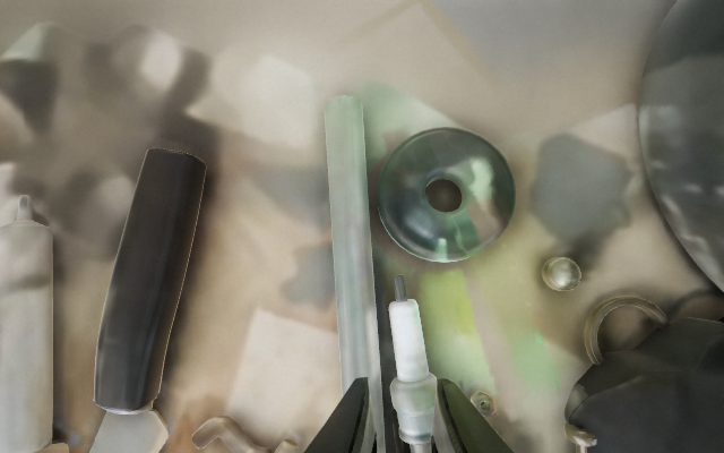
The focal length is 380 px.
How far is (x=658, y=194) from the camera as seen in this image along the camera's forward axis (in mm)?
126

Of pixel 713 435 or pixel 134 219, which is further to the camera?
pixel 134 219

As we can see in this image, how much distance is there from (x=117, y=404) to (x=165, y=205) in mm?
64

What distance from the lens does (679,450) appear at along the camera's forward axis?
0.312ft

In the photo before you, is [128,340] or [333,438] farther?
[128,340]

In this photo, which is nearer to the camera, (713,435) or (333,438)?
(333,438)

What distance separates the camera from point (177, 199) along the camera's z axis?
4.96 inches

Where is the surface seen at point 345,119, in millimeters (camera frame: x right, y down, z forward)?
(-6, -36, 129)

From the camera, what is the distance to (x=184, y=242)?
0.13 meters

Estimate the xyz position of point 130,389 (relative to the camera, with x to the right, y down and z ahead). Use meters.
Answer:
(-0.072, 0.051, 0.120)

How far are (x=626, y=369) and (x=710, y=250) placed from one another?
0.04 m

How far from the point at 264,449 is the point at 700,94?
16.7 cm

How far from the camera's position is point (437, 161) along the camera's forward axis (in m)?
0.12

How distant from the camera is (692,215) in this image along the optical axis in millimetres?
116

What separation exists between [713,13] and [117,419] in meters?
0.22

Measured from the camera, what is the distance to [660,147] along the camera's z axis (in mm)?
121

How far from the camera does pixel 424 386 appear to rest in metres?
0.12
